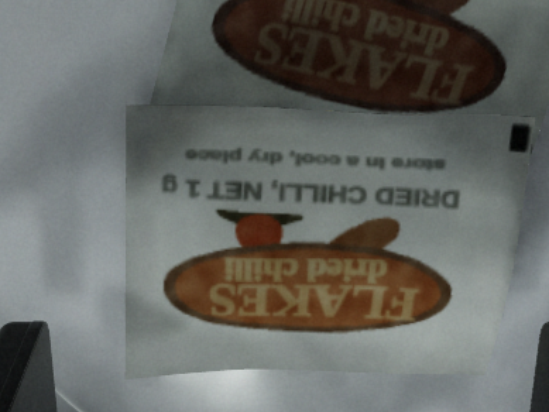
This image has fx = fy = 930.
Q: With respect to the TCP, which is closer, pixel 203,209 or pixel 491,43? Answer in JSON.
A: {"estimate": "pixel 203,209"}
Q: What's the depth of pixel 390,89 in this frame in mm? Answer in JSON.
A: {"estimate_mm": 144}
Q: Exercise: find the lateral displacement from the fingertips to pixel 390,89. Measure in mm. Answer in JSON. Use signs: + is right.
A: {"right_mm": 15}
